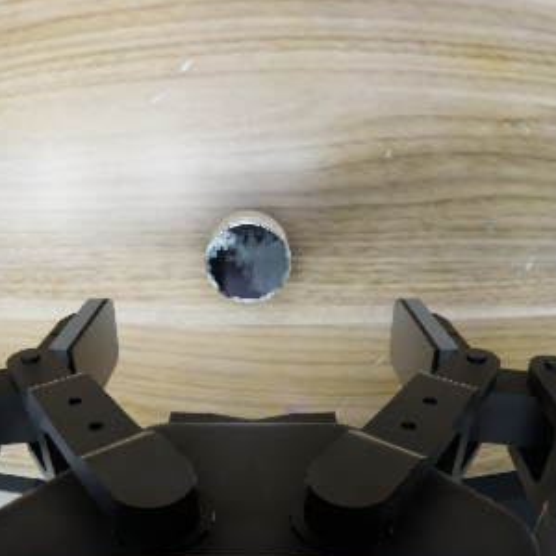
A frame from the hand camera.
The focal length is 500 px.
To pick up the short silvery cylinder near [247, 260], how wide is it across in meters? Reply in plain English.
That'd be about 0.034 m.
